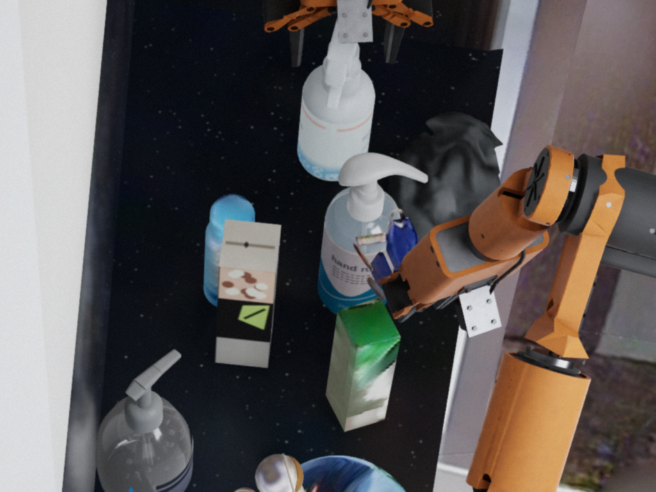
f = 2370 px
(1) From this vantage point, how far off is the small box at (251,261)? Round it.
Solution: 6 ft.
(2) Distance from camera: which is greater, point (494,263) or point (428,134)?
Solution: Point (428,134).
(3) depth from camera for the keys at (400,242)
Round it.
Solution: 6 ft.
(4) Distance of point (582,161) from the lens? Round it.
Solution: 5 ft.
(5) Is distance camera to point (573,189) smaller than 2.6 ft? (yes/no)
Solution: No.
